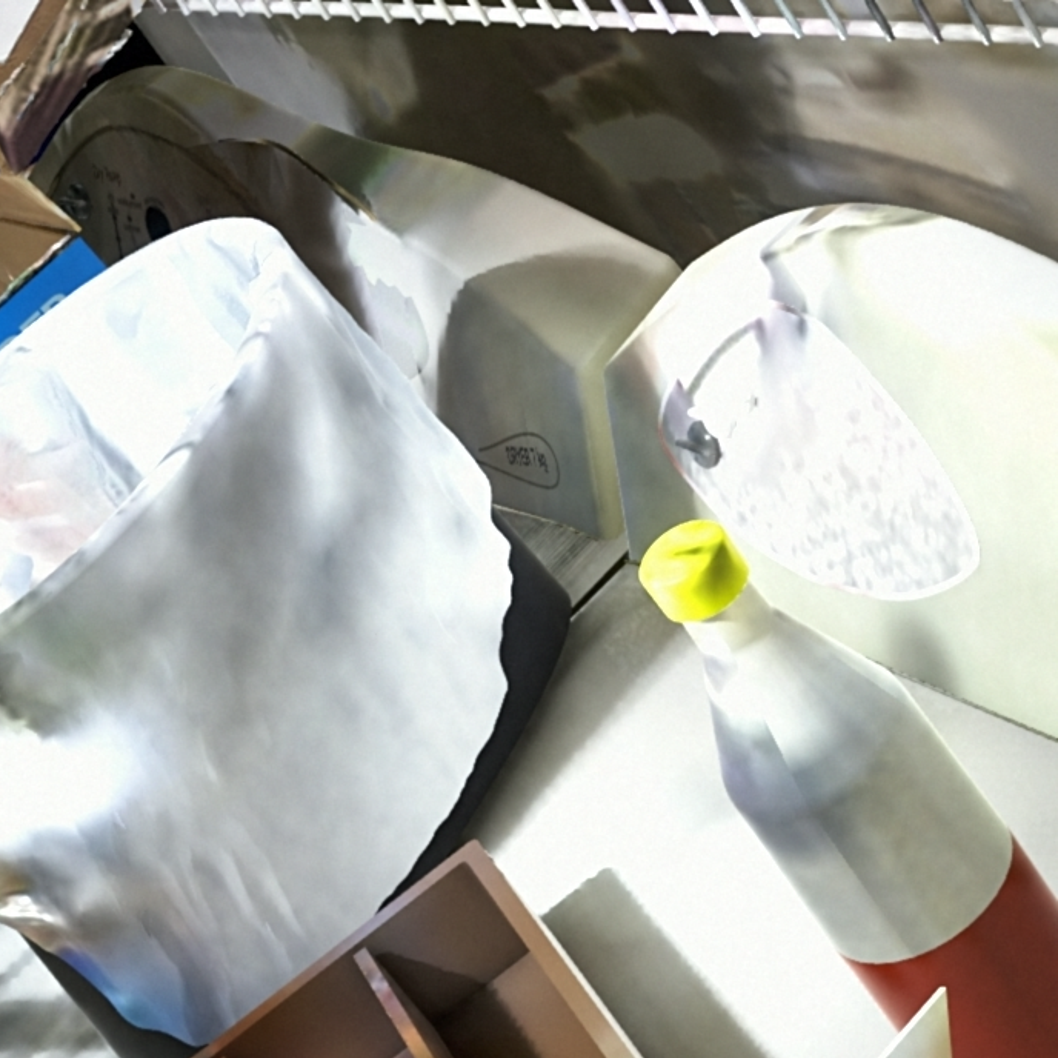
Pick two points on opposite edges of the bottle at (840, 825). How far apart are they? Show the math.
Actual size ~ 7.1 cm
Edge pixels: (779, 871), (948, 746)
Size in pixels = sqrt((948 - 779)**2 + (871 - 746)**2) = 210 px
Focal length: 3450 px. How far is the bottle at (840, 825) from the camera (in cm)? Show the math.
Depth = focal length * actual size / size in pixels = 3450 * 7.1 / 210 = 116.6 cm
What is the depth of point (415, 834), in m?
1.488
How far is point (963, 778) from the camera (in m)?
1.167
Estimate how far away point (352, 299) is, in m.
1.805
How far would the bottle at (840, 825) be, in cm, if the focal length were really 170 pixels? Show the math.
Depth = focal length * actual size / size in pixels = 170 * 7.1 / 210 = 5.7 cm
